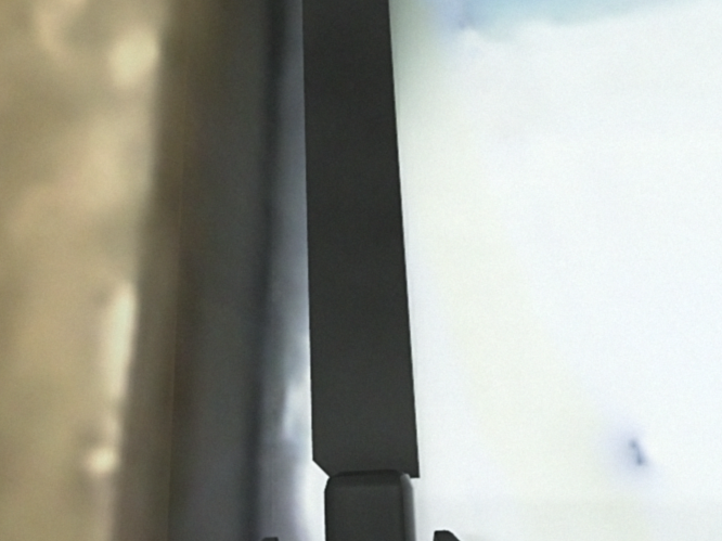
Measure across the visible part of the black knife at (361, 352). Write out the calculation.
True size ~ 2.4 cm
Edge pixels: (310, 356), (411, 350)
Size in the image = sqrt((411 - 310)**2 + (356 - 350)**2) = 101 px
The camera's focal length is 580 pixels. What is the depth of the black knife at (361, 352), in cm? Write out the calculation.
Depth = focal length * true size / size in the image = 580 * 2.4 / 101 = 13.8 cm
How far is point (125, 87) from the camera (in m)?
0.12
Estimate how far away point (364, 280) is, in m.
0.14
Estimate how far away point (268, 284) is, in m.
0.15
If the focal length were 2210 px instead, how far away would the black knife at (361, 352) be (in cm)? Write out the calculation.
Depth = focal length * true size / size in the image = 2210 * 2.4 / 101 = 52.5 cm
